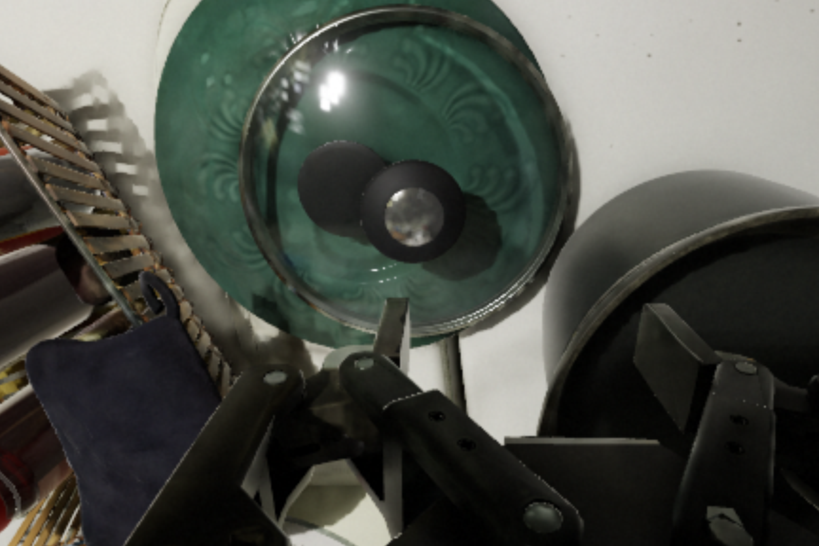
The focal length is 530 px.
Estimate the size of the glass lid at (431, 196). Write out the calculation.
Actual span ≈ 18.6 cm
Edges: (286, 51), (524, 289)
Apparent span = √((524 − 286)² + (289 − 51)²) = 337 px
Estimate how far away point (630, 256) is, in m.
0.23
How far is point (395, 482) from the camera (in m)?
0.10
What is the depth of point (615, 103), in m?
0.31
